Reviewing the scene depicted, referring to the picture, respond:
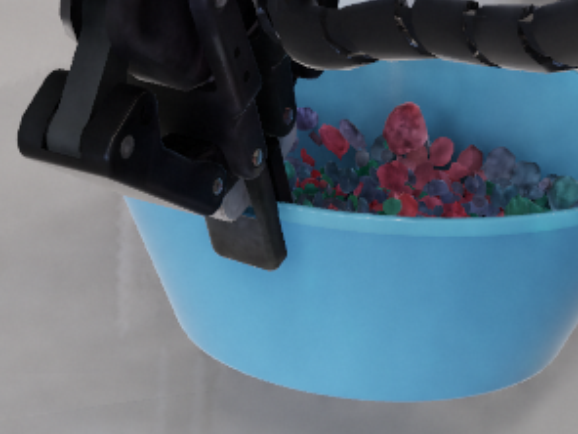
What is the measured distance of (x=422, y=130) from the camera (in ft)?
2.43

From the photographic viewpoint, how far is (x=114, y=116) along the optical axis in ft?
1.78

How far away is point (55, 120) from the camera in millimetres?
548

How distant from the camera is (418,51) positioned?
1.369 ft

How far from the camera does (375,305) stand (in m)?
0.64

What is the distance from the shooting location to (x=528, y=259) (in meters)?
0.64

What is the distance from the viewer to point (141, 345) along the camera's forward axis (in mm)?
793

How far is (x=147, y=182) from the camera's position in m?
0.56

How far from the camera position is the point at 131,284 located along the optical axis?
84.2 cm
